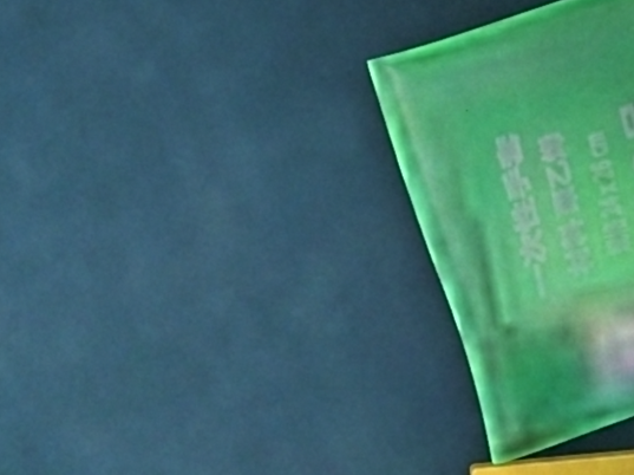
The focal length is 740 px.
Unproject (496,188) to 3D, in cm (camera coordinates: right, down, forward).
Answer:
(3.6, -0.9, 14.8)

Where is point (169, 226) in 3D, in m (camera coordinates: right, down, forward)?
(-0.032, -0.002, 0.161)

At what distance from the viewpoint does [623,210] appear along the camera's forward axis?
14.4 cm

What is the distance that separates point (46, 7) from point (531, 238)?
0.377 feet

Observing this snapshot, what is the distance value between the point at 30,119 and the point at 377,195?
0.256 ft

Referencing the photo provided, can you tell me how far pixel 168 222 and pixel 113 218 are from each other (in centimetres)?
1.2

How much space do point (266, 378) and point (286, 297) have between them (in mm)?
18

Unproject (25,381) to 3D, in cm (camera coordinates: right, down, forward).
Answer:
(-6.4, 3.2, 16.2)

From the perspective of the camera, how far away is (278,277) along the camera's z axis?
0.157 meters

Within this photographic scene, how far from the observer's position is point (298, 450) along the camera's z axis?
0.154 meters

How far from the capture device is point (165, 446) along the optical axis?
157 mm

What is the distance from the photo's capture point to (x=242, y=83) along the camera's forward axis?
0.162m

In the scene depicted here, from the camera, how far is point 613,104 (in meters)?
0.146

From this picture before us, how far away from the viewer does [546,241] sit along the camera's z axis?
0.146 meters

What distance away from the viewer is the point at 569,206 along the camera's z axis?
14.6 centimetres

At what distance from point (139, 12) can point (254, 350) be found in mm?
77

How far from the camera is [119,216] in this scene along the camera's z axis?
16.3 cm

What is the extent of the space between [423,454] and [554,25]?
9.1 centimetres
